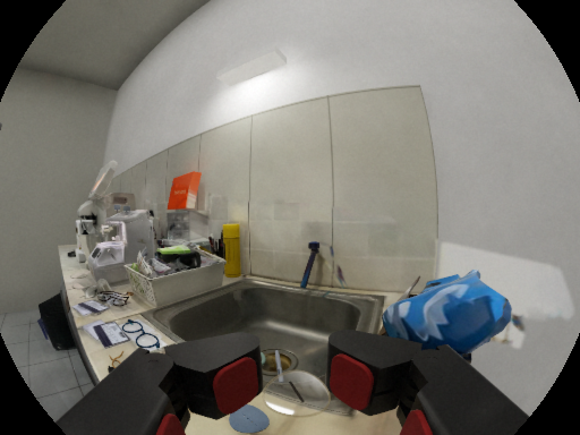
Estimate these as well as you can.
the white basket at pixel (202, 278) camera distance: 55 cm
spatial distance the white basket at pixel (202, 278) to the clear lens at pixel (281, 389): 51 cm
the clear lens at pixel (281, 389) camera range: 11 cm
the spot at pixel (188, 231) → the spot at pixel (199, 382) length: 78 cm
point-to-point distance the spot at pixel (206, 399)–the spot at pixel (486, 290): 23 cm
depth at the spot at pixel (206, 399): 8 cm
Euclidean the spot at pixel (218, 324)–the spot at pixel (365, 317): 40 cm
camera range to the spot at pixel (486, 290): 13 cm
